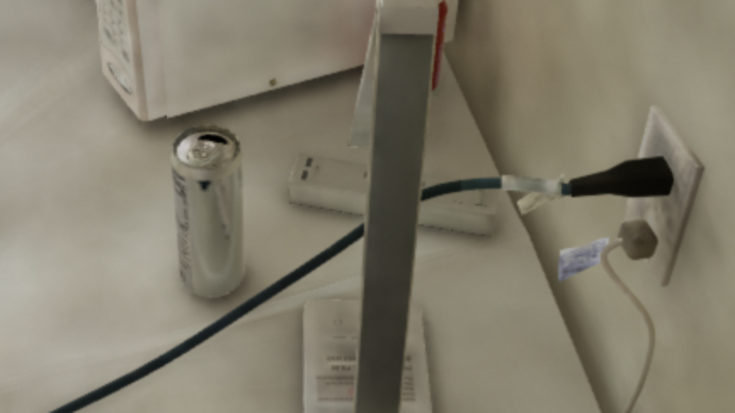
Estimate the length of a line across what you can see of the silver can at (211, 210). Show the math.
True size ≈ 5.5 cm
Edge pixels: (175, 211), (243, 210)
Size in the image = √((243 − 175)² + (211 − 210)²) = 68 px
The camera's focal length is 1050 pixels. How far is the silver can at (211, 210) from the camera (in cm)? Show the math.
Depth = focal length × true size ÷ size in the image = 1050 × 5.5 ÷ 68 = 84.9 cm
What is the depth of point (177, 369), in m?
0.866
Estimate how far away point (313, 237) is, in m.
0.992
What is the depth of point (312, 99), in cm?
115.4
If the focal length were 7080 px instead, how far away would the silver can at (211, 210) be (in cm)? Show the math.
Depth = focal length × true size ÷ size in the image = 7080 × 5.5 ÷ 68 = 572.6 cm
